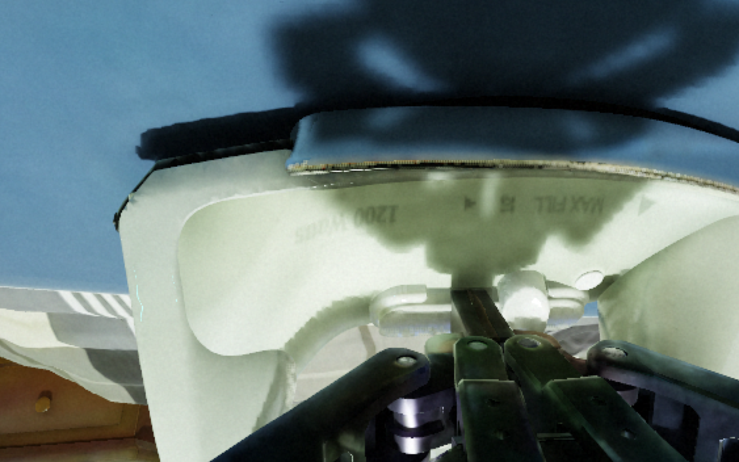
Camera-to-spot at pixel (x=462, y=368) range? Answer in centimetres.
11 centimetres, roughly.
For this image, is the camera closer to the spot at pixel (x=654, y=408) or not, when compared with the spot at pixel (x=332, y=435)?
No
How far back from the lens is the spot at pixel (x=714, y=0)? Answer in centimetres.
That's 13 centimetres.
From where this photo was taken, how far away is the spot at pixel (x=600, y=251)? Answer in centimetres.
Looks like 16 centimetres.
For my depth test, please say which of the spot at pixel (x=164, y=9) and the spot at pixel (x=343, y=431) is the farther object.
The spot at pixel (x=164, y=9) is deeper.
